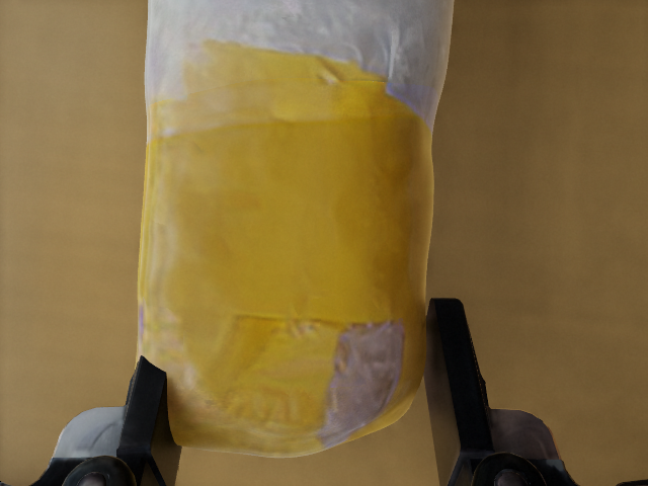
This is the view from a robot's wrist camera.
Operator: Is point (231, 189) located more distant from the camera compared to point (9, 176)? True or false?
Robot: false
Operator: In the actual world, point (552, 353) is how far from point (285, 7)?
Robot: 147mm
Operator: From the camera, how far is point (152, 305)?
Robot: 114mm
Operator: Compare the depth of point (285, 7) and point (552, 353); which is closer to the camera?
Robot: point (285, 7)
